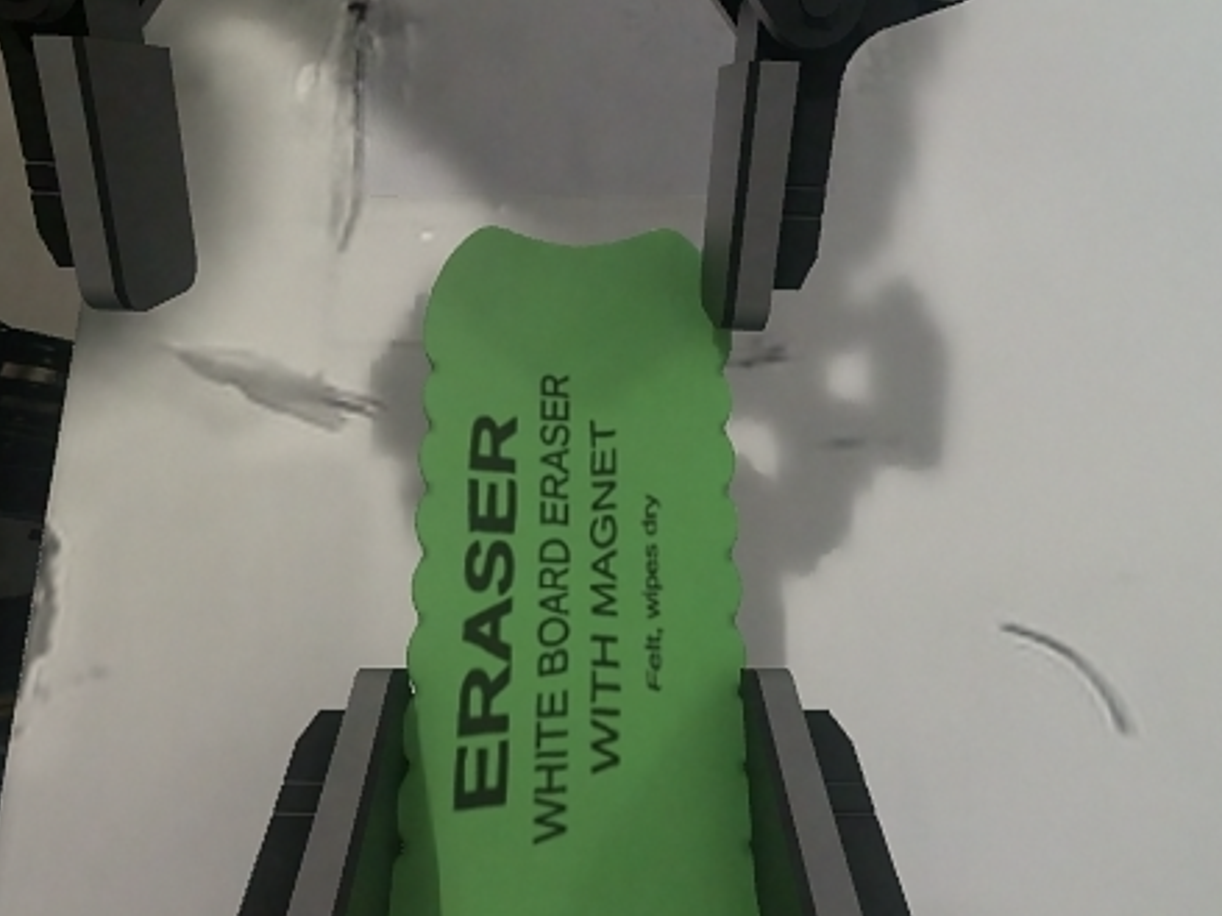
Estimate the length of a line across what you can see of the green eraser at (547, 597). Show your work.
True size: about 5.1 cm
Opposite edges: (411, 597), (739, 597)
Apparent size = 739 - 411 = 328 px
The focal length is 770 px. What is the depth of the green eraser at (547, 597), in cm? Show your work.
Distance from the camera = focal length * true size / apparent size = 770 * 5.1 / 328 = 12.0 cm
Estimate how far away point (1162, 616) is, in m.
0.203
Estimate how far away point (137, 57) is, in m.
0.111
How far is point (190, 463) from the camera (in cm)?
21.3
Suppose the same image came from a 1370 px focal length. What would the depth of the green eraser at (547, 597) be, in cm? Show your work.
Distance from the camera = focal length * true size / apparent size = 1370 * 5.1 / 328 = 21.3 cm
